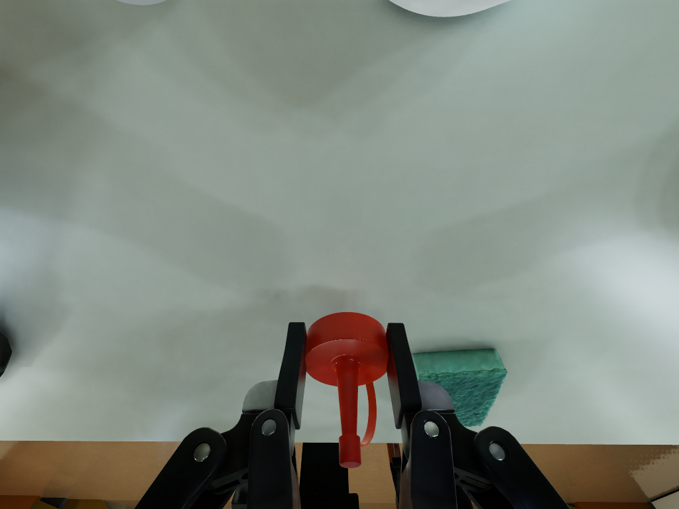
- the point at 392,420 z distance from camera (centimeters): 25.8
- the point at 404,259 depth estimate (centimeters): 14.7
- depth at the red lid at 337,339 (centimeters): 11.1
- distance camera to the point at 423,293 (centimeters): 16.2
- true distance the red lid at 337,339 to the point at 206,151 (centimeters): 9.8
- which farther the point at 278,246 or the point at 206,151: point at 278,246
- the point at 290,364 depth from viewpoint (centimeters): 10.3
- the point at 385,7 camera depth (centimeters): 8.7
